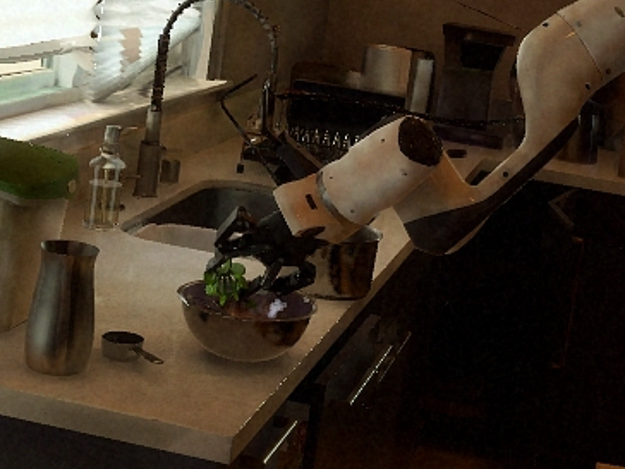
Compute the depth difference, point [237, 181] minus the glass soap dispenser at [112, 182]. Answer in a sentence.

Point [237, 181] is 0.66 m farther back.

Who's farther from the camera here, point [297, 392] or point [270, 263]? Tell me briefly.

Point [297, 392], by depth.

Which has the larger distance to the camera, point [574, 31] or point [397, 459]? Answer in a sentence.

Point [397, 459] is farther.

